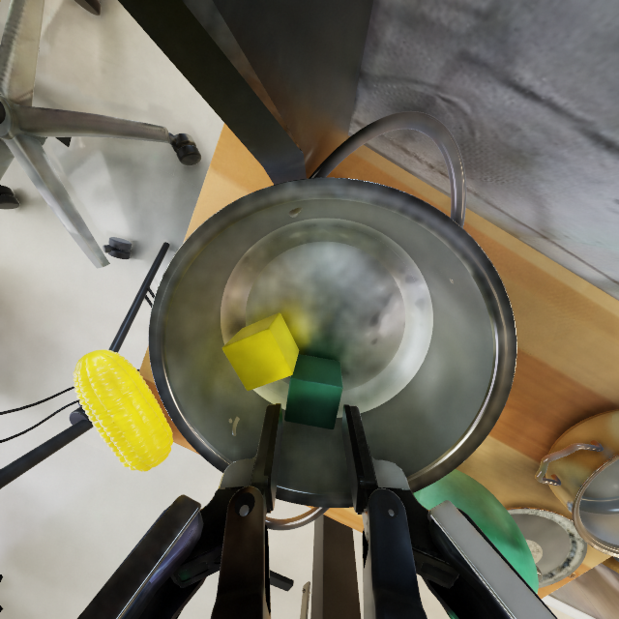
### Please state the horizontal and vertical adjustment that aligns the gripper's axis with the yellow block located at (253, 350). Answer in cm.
To center the yellow block located at (253, 350) on the tool axis, the gripper moves 3.1 cm left and 3.5 cm up.

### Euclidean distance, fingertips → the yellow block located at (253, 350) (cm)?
The fingertips are 4.8 cm from the yellow block located at (253, 350).

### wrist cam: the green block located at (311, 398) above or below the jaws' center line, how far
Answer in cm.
You need 0.7 cm up.

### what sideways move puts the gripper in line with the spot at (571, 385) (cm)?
Should be 16.5 cm right.

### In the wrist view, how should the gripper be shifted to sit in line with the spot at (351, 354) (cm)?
Move the gripper 2.6 cm right and 1.5 cm up.

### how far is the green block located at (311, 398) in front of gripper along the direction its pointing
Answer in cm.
0.6 cm from the fingertips.

